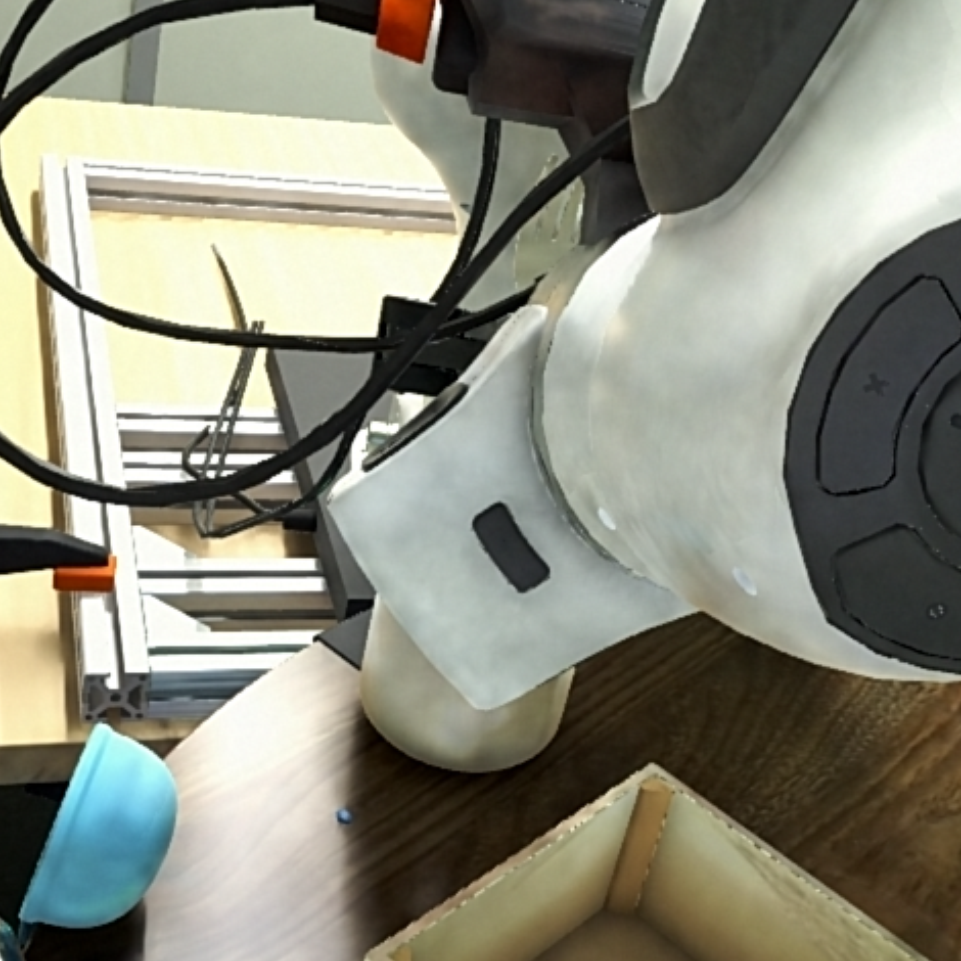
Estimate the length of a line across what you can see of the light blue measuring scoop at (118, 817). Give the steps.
Real span ≈ 5.6 cm
Edges: (74, 928), (146, 748)
Apparent span = √((146 − 74)² + (928 − 748)²) = 194 px
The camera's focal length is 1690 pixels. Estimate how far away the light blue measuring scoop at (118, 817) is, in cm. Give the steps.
Depth = focal length × real span ÷ apparent span = 1690 × 5.6 ÷ 194 = 48.8 cm
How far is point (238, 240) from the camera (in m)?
1.563
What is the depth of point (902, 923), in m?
0.604
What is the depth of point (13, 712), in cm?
97.4
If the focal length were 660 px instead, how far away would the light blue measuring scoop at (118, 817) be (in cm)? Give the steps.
Depth = focal length × real span ÷ apparent span = 660 × 5.6 ÷ 194 = 19.1 cm
